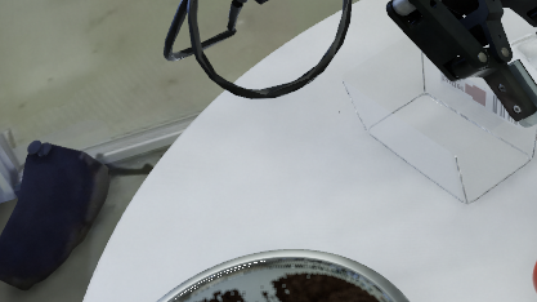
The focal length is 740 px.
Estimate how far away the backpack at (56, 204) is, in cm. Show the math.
Actual span ≈ 32.6 cm
Endpoints: (31, 287), (74, 149)
Span in the image = √((74 - 31)² + (287 - 149)²) = 145 px
Depth = focal length · actual span / span in the image = 740 · 32.6 / 145 = 166.4 cm
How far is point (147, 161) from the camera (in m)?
1.956
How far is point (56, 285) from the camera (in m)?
1.676
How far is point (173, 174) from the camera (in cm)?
69.2
